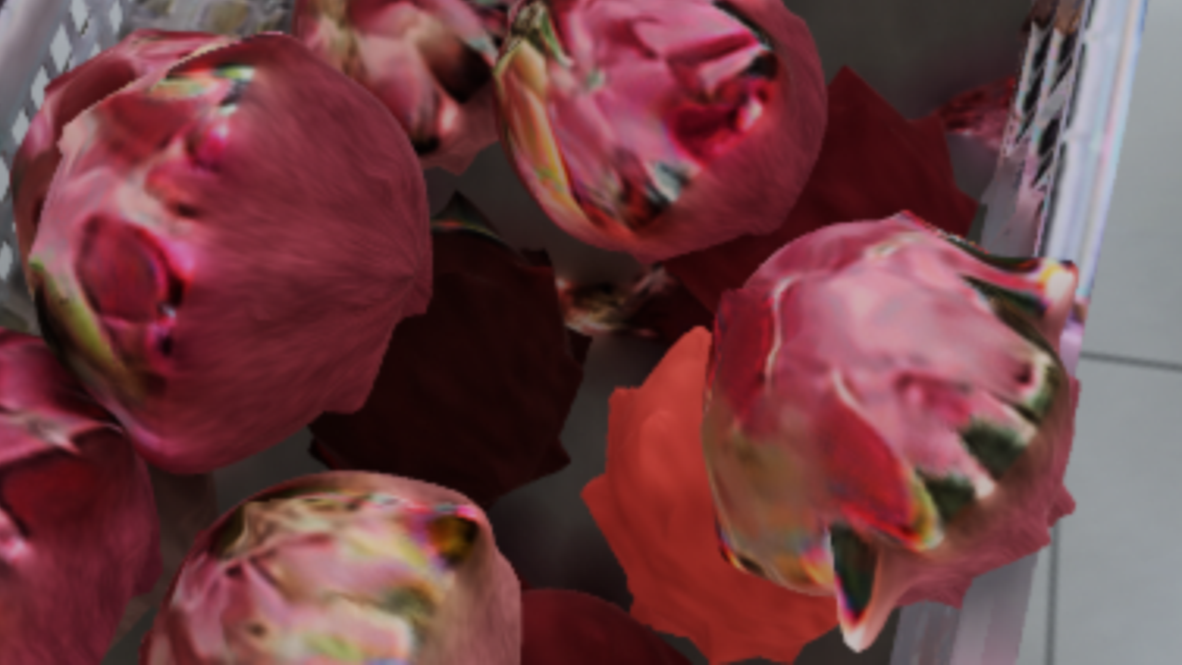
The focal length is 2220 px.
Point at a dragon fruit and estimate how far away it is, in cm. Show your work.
Location: (838, 462)
Opposite edges: (878, 630), (900, 213)
Apparent size = √((900 − 878)² + (630 − 213)²) = 418 px
Real size ≈ 10.2 cm
Distance = focal length × real size ÷ apparent size = 2220 × 10.2 ÷ 418 = 54.2 cm
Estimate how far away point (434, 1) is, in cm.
67.9
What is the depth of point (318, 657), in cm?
54.6
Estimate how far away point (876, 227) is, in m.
0.556
